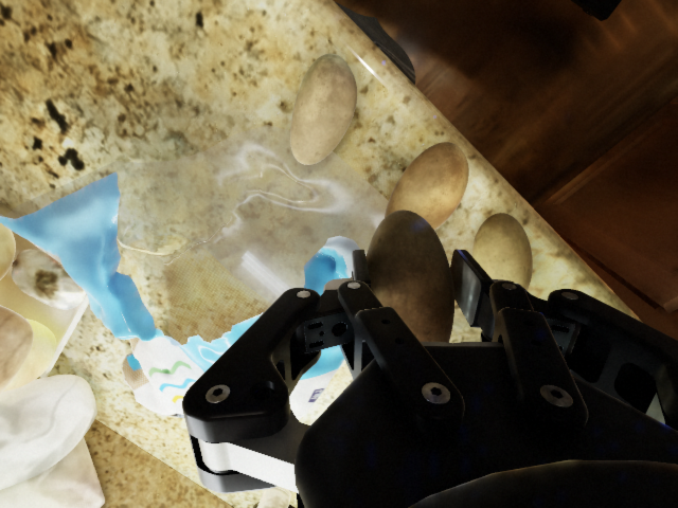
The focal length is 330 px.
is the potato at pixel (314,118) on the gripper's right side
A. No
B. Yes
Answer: A
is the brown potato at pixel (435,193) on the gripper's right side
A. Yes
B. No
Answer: A
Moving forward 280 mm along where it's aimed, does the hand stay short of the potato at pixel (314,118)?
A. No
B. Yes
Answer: A
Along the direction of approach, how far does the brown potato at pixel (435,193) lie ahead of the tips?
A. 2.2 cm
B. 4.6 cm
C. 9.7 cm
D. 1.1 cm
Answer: C
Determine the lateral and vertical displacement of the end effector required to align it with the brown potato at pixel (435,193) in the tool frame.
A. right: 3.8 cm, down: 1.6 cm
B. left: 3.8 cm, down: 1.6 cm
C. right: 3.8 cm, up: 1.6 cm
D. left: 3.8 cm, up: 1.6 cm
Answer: C
